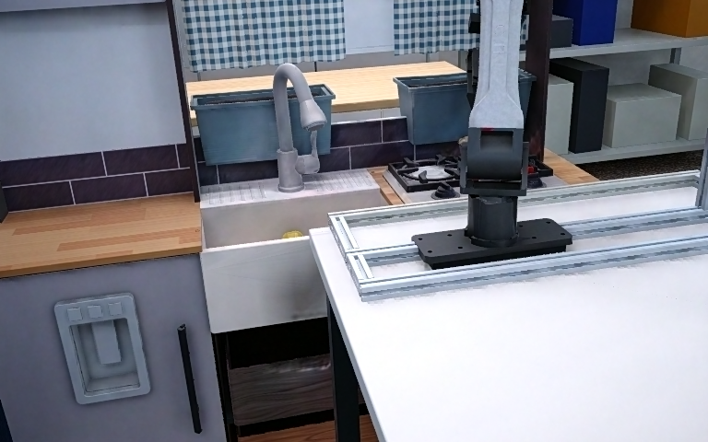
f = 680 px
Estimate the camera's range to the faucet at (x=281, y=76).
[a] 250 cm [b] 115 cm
b
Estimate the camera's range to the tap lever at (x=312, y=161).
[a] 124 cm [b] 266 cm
a
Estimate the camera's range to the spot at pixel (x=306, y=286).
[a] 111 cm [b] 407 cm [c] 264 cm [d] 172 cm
a
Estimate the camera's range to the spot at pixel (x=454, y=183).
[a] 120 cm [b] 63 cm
a
